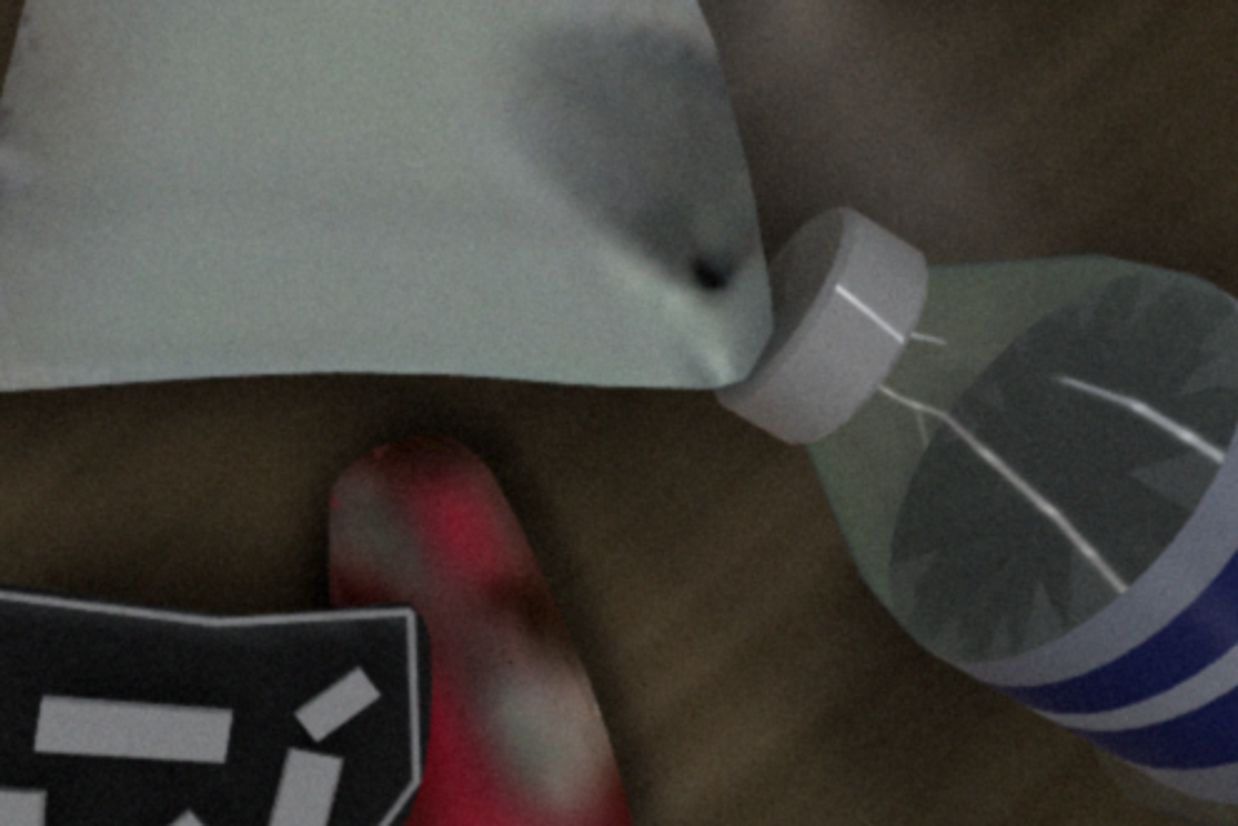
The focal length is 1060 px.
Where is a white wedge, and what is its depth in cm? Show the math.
Location: (415, 51)
Opposite edges: (15, 45), (713, 40)
Span in pixels = sqrt((713 - 15)^2 + (45 - 40)^2) = 698 px
Real span ≈ 8.0 cm
Depth = focal length * real span / span in pixels = 1060 * 8.0 / 698 = 12.1 cm
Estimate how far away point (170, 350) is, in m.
0.12
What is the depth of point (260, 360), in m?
0.12
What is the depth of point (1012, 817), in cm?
16.1
